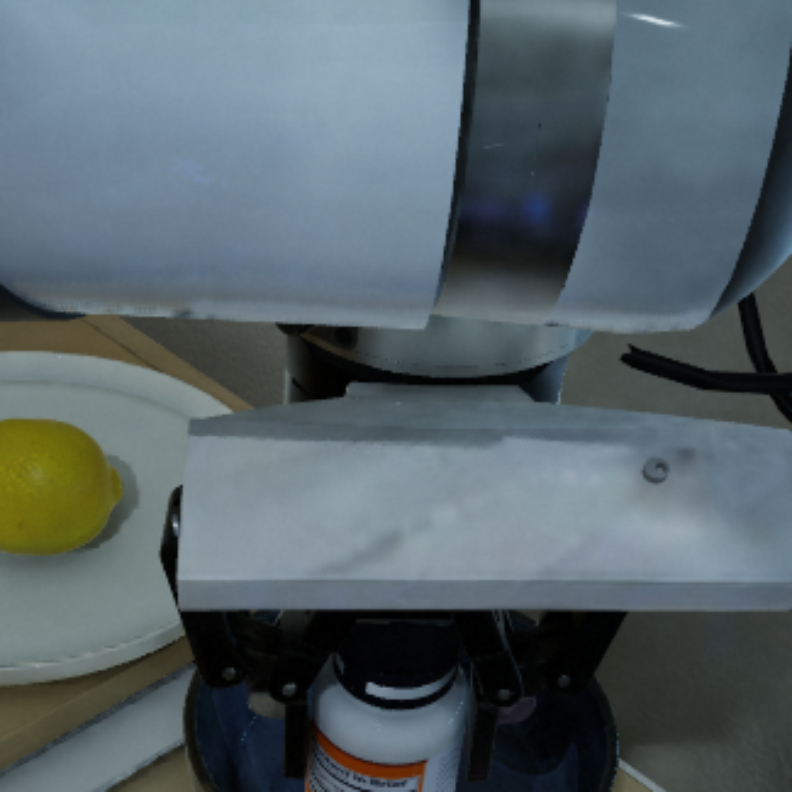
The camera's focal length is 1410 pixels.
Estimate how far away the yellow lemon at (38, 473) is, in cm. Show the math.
True span ≈ 6.6 cm
Opposite edges: (38, 419), (38, 555)
Span in pixels = 555 - 419 = 136 px
Depth = focal length · true span / span in pixels = 1410 · 6.6 / 136 = 68.4 cm
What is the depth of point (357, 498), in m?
0.29
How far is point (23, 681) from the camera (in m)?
0.62
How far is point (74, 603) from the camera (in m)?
0.67
